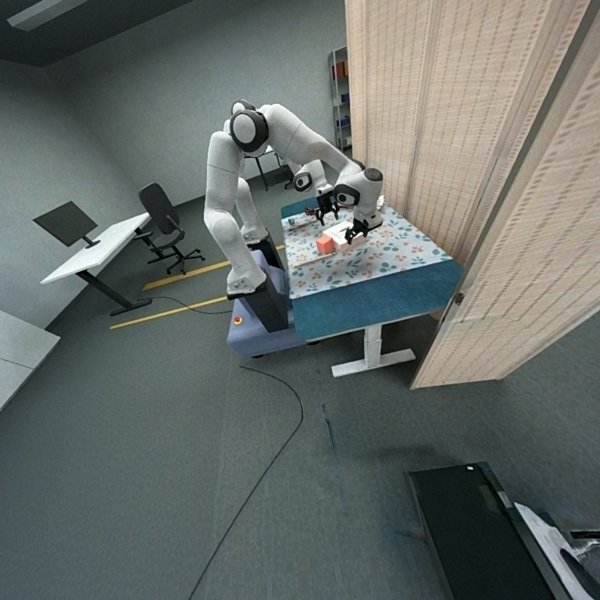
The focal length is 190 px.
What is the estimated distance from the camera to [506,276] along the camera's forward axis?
20.32 inches

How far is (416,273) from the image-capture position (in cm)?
80.8

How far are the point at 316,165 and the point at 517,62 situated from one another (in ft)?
2.333

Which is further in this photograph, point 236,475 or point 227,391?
point 227,391

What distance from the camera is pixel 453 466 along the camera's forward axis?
2.558 feet

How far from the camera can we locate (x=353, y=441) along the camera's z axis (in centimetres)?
108.0

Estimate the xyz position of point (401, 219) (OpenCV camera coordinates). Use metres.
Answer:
(0.582, -0.461, 1.094)

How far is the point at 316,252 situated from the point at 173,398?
163.2 centimetres

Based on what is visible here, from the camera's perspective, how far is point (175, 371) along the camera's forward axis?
68.33 inches

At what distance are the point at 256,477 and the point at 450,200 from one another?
6.014 feet

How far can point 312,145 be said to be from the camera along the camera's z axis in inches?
25.76

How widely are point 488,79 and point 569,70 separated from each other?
0.709 metres

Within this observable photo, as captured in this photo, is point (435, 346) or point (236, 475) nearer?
point (435, 346)

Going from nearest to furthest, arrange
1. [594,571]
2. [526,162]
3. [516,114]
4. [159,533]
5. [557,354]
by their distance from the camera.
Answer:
[526,162] → [516,114] → [594,571] → [159,533] → [557,354]

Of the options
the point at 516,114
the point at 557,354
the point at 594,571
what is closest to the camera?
the point at 516,114

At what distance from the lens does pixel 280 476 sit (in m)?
1.061

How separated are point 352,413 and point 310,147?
135.7 centimetres

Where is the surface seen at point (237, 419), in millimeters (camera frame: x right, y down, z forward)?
(-431, 827, 1320)

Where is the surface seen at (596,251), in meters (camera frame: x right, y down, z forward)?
(0.723, -0.119, 0.463)

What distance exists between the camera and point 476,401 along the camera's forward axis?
1.054m

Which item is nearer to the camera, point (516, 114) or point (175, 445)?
point (516, 114)

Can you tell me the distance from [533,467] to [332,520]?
946mm

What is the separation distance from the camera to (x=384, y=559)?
79.7 centimetres
